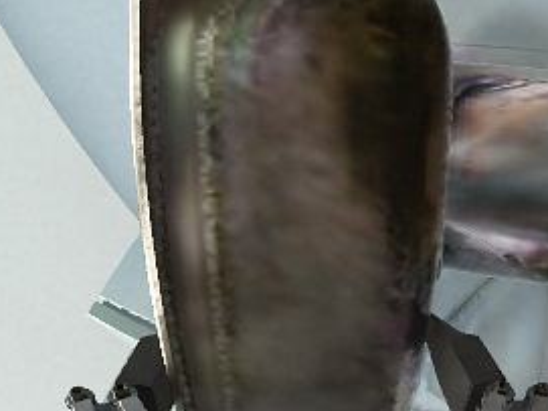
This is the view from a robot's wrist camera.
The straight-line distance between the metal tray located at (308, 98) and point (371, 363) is 3.7 in.
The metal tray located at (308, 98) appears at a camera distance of 4.2 in.
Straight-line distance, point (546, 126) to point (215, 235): 21.1 in.
